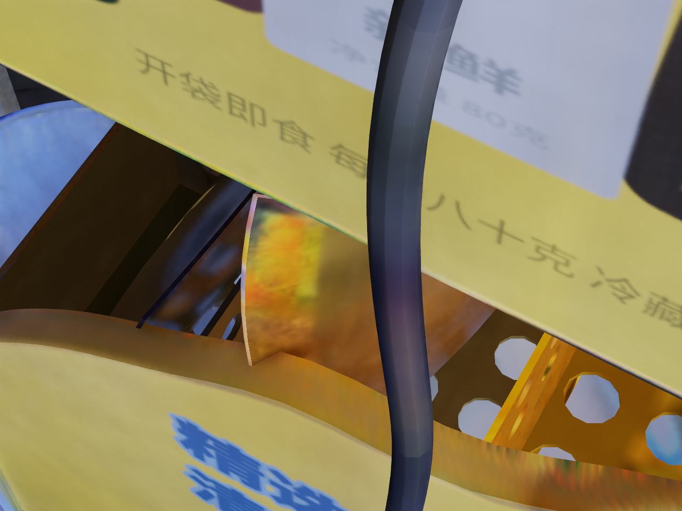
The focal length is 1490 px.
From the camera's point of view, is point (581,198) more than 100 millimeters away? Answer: Yes.
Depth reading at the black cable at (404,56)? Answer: 151 millimeters.
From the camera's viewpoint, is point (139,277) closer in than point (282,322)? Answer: No.
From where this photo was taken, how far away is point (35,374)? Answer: 435 millimeters.
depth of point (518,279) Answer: 246 millimeters.
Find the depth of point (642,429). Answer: 479 millimeters.
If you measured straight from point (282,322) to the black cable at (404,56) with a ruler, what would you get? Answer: 202 millimeters.
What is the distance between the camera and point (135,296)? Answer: 453 millimeters.
